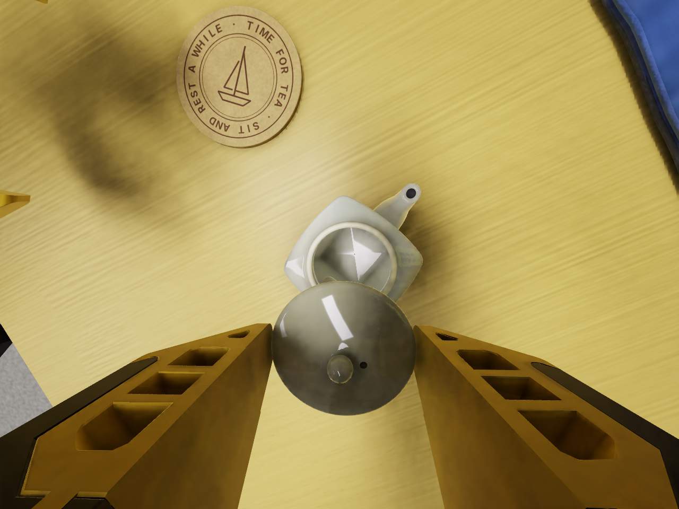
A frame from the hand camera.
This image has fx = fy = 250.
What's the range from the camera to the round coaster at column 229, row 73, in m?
0.182 metres.
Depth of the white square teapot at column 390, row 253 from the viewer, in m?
0.124 metres.
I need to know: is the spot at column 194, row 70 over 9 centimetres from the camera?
Yep.
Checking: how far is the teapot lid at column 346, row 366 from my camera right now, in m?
0.076 metres.
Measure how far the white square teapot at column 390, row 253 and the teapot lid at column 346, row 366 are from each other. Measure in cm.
6.4 centimetres.
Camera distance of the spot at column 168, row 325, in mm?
214 millimetres.
